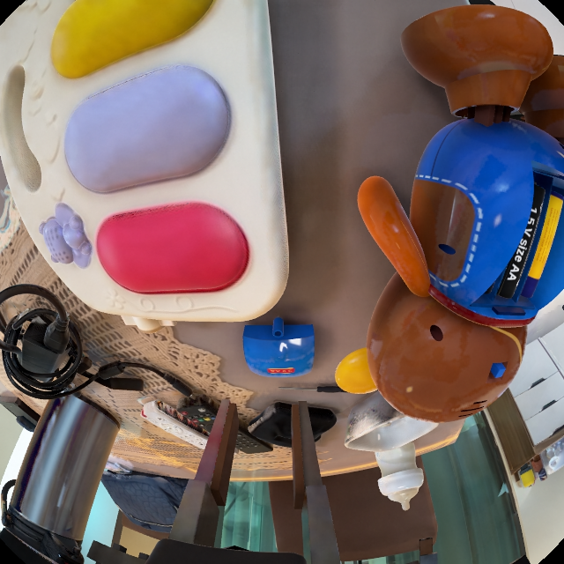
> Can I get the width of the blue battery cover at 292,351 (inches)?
It measures about 1.9 inches.
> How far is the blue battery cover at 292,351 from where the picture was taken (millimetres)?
That's 173 millimetres.
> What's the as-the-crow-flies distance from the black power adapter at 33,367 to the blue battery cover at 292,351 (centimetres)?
Around 28.0 centimetres, point to point.
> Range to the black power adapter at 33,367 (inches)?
Its depth is about 7.2 inches.
